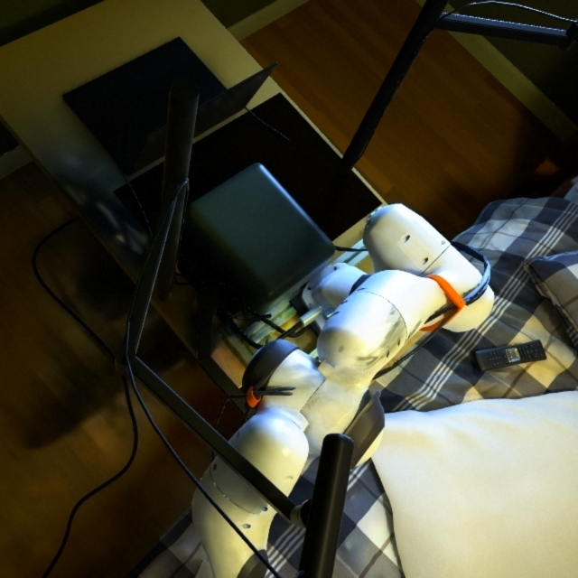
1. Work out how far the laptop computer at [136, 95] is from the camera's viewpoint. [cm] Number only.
151
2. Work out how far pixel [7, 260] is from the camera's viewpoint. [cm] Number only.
205
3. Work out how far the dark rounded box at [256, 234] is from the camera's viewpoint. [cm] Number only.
132
